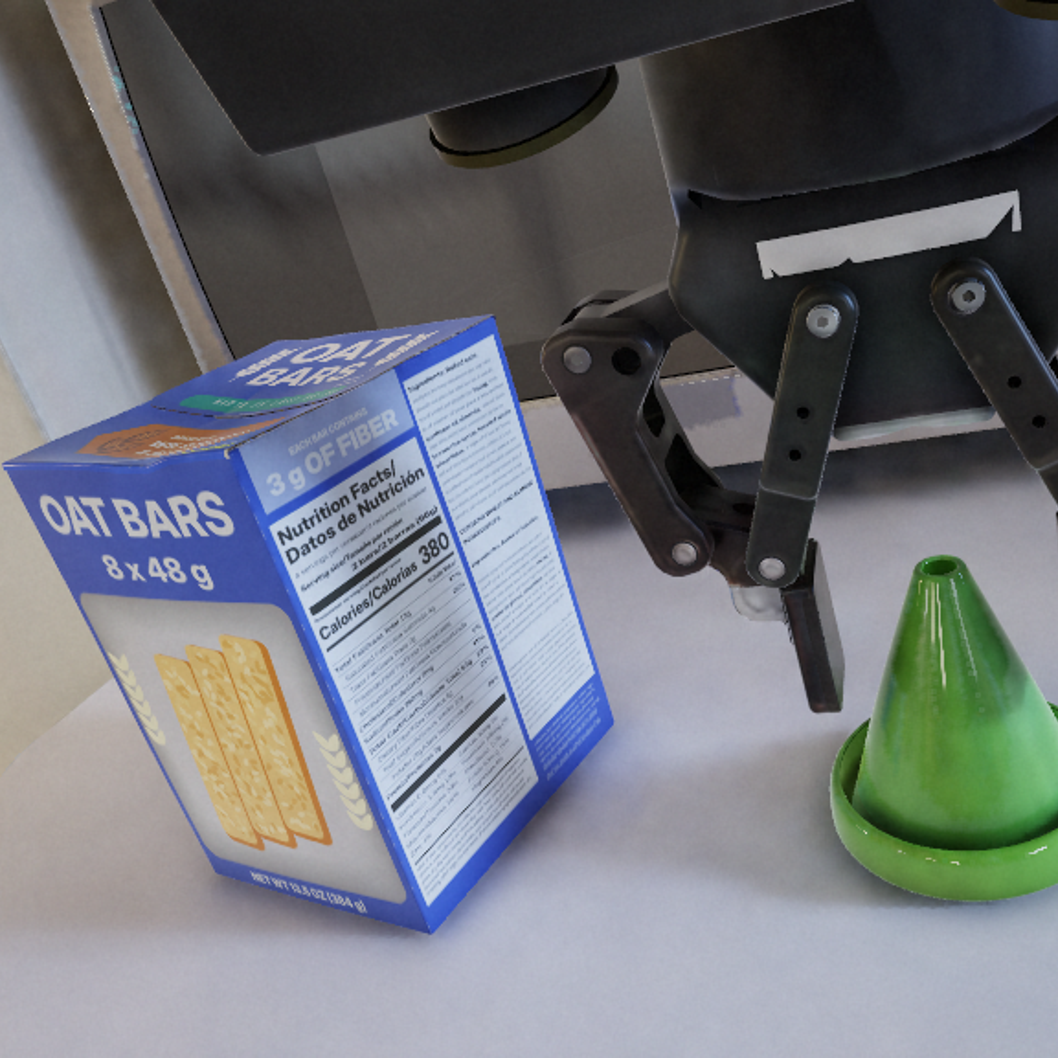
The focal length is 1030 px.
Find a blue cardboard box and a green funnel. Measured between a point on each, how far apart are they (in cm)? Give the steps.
Blue cardboard box: pixel (355, 566), depth ≈ 24.3 cm
Green funnel: pixel (987, 761), depth ≈ 23.5 cm
Gap across the image ≈ 15.3 cm
Depth gap = 24.3 - 23.5 = 0.8 cm
Total distance = sqrt(gap across the image^2 + depth gap^2) = sqrt(15.3^2 + 0.8^2) = 15.3 cm
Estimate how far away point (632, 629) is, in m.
0.393
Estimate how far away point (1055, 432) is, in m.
0.189
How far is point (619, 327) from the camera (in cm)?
20.1
